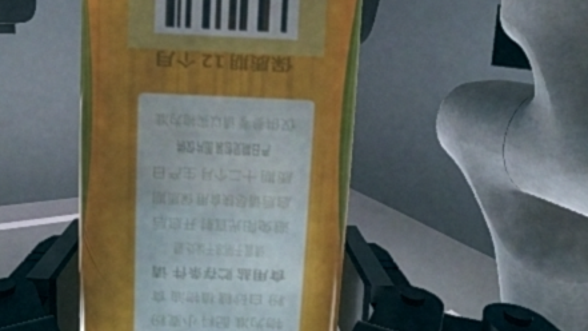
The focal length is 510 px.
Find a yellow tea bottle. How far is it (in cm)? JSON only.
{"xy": [248, 32], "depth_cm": 9.6}
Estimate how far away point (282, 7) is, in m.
0.096
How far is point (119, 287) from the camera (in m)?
0.103
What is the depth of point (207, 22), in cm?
9.6
